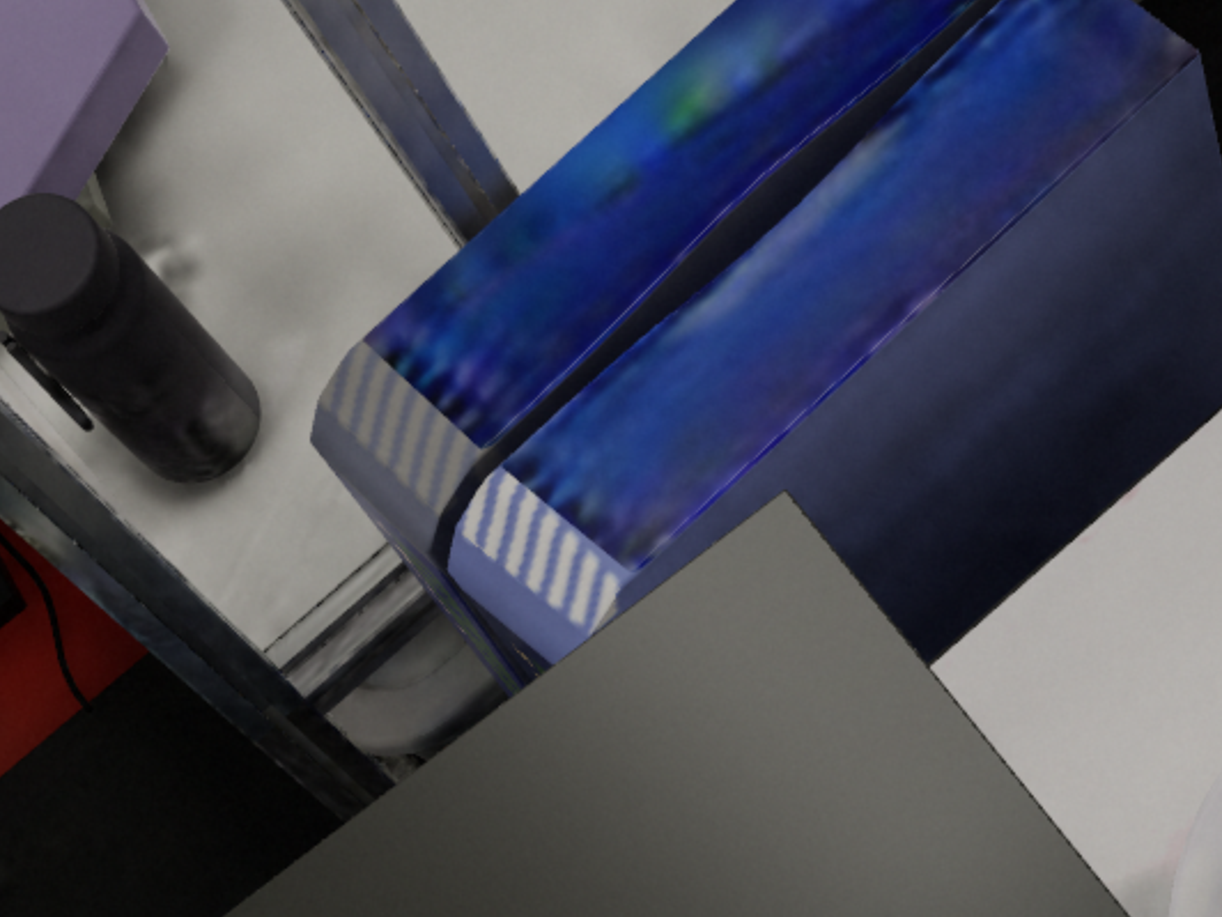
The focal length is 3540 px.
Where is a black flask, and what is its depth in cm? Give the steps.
Location: (194, 421)
Endpoints: (55, 399), (167, 287)
Apparent size = √((167 − 55)² + (399 − 287)²) = 158 px
Actual size ≈ 8.5 cm
Distance = focal length × actual size ÷ apparent size = 3540 × 8.5 ÷ 158 = 190.4 cm
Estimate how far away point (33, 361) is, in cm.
187.4
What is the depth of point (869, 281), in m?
1.717
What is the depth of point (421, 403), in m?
1.735
